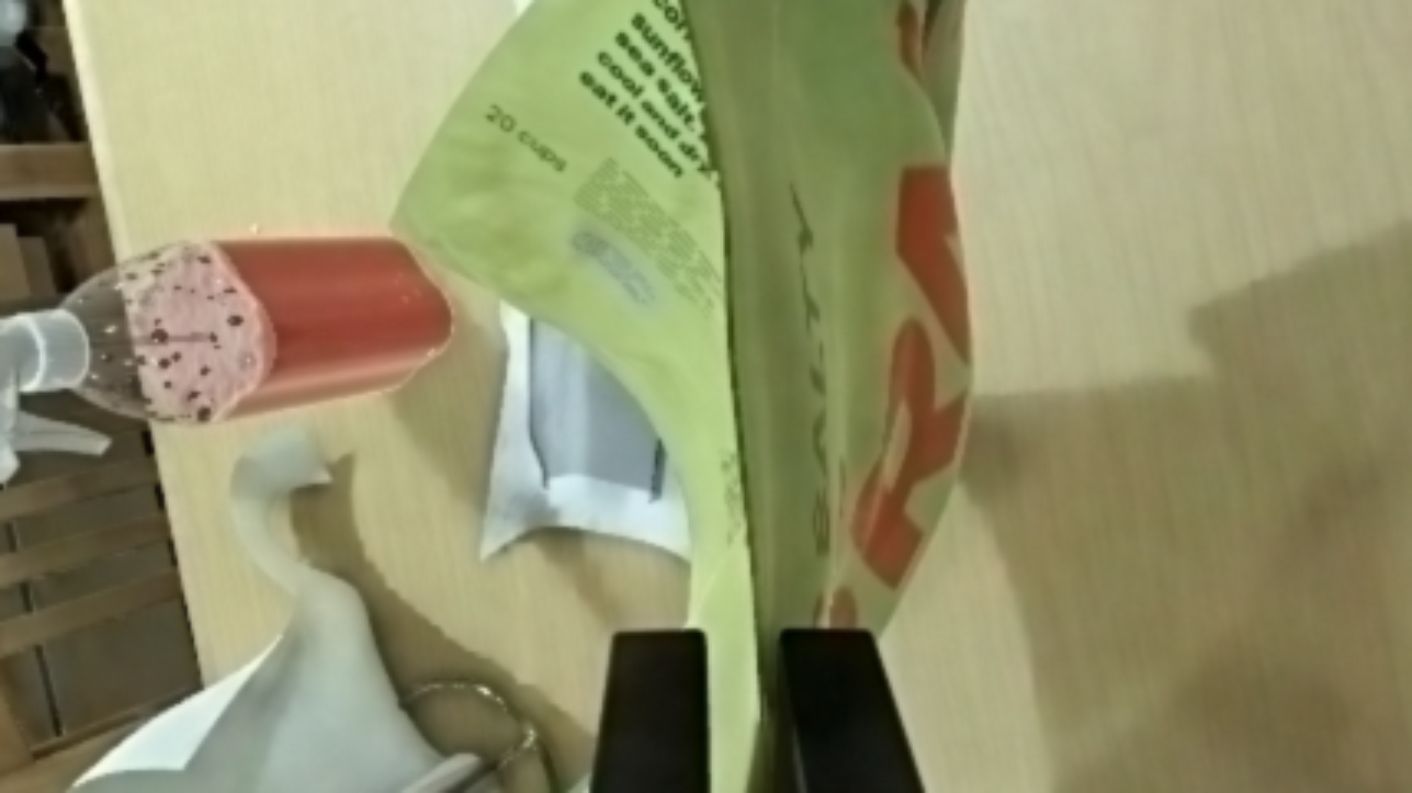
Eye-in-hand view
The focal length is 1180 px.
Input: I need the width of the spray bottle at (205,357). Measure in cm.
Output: 8.4cm.
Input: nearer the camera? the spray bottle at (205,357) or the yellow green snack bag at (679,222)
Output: The yellow green snack bag.
